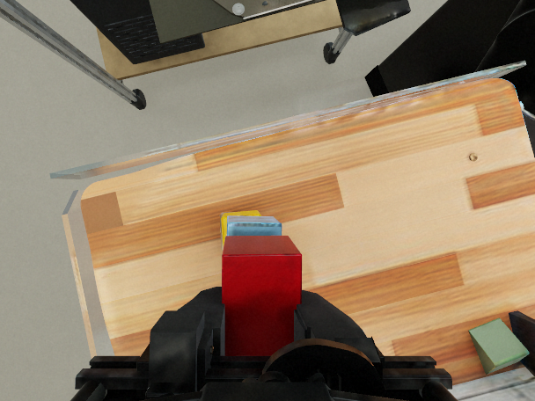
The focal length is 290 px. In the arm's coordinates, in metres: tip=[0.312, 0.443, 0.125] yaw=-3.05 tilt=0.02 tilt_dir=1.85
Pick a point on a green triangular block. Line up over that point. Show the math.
Green triangular block: at (489, 344)
Spot straight below the gripper: (258, 291)
Offset right in the picture ≈ 0.194 m
Offset up in the picture ≈ -0.076 m
Picture right, in the arm's axes = (cos(yaw), sin(yaw)) = (cos(-3.05), sin(-3.05)) = (-0.996, -0.091)
Picture up, in the arm's axes = (-sin(yaw), cos(yaw)) = (0.091, -0.996)
Move = offset right · picture right + offset up · picture up = 0.194 · (-0.996, -0.091) + (-0.076) · (0.091, -0.996) = (-0.200, 0.058) m
Target = tip + move = (0.312, 0.443) + (-0.200, 0.058) = (0.112, 0.501) m
Length of the move = √((-0.200)² + 0.058²) = 0.208 m
Lined up before moving (within 0.02 m)? 0.208 ≥ 0.02, so no
